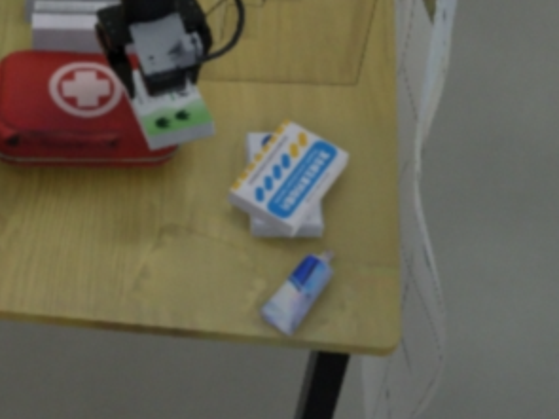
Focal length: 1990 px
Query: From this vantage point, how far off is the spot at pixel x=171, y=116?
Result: The depth is 205 cm.
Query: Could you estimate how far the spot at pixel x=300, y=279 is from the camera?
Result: 209 cm from the camera.
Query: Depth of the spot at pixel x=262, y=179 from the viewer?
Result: It's roughly 214 cm from the lens.
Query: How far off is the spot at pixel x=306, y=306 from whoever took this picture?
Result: The spot at pixel x=306, y=306 sits about 209 cm away.
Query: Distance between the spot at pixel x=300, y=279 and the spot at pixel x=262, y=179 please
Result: The distance is about 12 cm.
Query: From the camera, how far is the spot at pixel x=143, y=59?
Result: Estimated at 197 cm.
